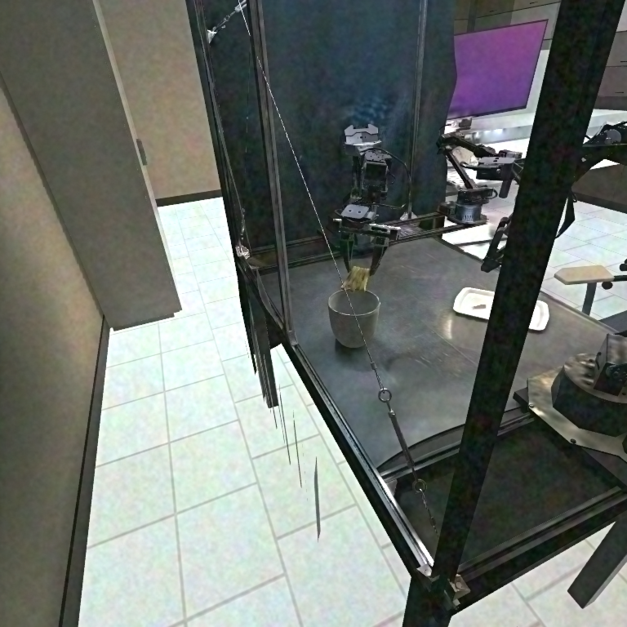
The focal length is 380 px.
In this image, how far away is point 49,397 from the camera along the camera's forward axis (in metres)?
1.34

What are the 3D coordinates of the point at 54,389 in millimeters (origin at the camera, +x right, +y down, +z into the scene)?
(-965, 281, 1399)

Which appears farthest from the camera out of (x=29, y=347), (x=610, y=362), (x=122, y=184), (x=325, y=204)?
(x=122, y=184)

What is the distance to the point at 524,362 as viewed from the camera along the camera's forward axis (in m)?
0.85

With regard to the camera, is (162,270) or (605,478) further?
(162,270)

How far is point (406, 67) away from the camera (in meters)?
1.36

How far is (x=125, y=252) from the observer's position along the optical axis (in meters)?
2.20

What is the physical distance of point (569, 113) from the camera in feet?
0.65

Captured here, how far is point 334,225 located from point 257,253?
63.1 cm

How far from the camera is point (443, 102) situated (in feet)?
5.04

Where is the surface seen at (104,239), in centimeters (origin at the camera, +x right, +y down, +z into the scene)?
(-118.2, -41.7, 212.0)

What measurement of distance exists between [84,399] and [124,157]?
123.7cm

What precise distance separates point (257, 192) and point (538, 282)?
4.024 feet

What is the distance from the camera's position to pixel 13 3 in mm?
1558

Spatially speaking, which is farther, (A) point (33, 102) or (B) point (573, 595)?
(A) point (33, 102)

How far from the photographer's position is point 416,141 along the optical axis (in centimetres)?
151.7

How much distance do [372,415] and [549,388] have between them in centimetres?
34.4
